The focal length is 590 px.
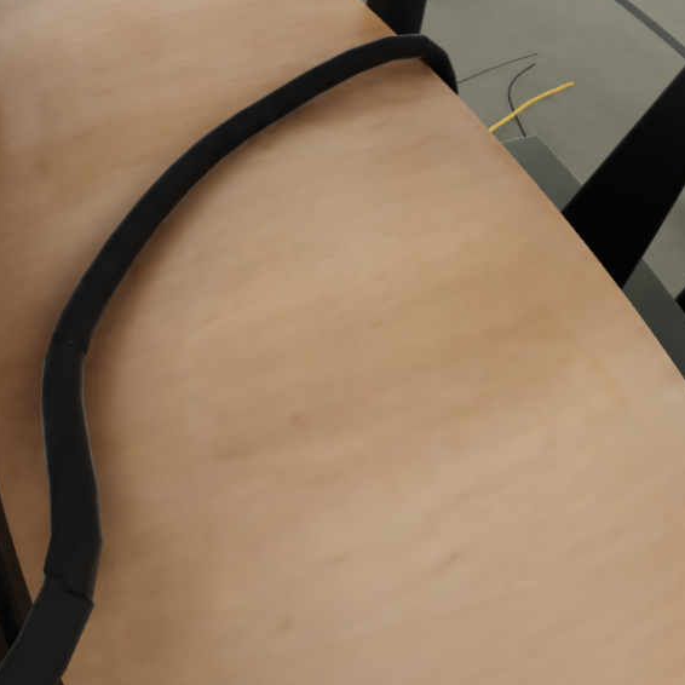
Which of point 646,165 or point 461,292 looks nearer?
point 461,292

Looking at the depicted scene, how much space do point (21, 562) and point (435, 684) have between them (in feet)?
0.195

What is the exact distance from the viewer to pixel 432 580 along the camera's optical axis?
0.074 meters

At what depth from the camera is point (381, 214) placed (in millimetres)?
105

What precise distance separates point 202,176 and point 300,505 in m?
0.062

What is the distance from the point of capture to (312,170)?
109 millimetres

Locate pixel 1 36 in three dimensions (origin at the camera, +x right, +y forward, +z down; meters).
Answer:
(-0.098, 0.133, -0.088)

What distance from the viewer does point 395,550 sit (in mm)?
76

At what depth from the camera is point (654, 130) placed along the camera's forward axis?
41.5cm

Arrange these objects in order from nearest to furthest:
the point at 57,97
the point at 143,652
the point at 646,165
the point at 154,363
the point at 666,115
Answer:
the point at 143,652 < the point at 154,363 < the point at 57,97 < the point at 646,165 < the point at 666,115

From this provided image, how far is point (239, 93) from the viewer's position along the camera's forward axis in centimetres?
12.0

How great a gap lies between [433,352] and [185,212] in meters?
0.051

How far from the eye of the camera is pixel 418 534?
77mm

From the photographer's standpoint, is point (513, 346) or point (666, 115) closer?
point (513, 346)

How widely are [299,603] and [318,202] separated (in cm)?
6.8

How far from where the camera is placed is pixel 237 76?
0.123 m

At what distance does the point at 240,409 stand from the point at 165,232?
37 mm

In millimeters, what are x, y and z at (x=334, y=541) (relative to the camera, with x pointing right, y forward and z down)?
(-1, 76, 27)

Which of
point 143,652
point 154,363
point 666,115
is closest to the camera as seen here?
point 143,652

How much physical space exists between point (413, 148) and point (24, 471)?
0.092 metres

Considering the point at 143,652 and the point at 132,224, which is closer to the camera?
the point at 143,652

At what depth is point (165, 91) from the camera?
0.393 feet

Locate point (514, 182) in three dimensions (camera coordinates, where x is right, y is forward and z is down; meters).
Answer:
(0.034, 0.112, -0.033)
